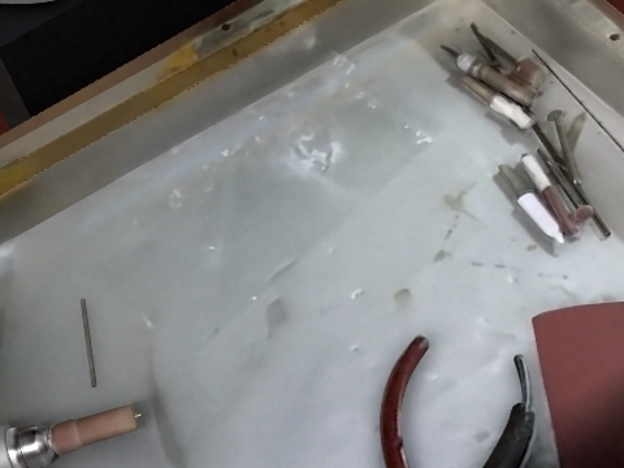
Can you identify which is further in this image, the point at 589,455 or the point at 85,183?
the point at 85,183

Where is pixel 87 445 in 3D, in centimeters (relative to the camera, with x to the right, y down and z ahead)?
(-9.6, 9.0, 50.9)

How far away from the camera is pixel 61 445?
1.650 ft

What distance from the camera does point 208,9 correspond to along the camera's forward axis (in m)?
0.65

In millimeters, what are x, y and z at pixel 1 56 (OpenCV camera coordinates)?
(-153, -87, 586)

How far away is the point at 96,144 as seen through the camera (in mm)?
581

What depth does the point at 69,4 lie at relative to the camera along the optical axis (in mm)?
592

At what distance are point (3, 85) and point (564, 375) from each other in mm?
352

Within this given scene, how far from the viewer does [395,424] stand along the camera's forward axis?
49.6 centimetres

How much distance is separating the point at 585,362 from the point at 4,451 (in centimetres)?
24.8

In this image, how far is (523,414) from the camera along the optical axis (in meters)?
0.49

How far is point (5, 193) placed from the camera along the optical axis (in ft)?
1.87

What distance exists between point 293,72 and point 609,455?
0.26 metres

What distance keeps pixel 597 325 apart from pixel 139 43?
0.934 ft

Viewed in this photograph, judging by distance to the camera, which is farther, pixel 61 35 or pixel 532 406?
pixel 61 35

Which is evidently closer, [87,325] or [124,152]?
[87,325]

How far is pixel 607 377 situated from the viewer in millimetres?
499

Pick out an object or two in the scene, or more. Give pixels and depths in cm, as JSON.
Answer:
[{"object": "pliers", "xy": [388, 417], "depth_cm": 49.8}]
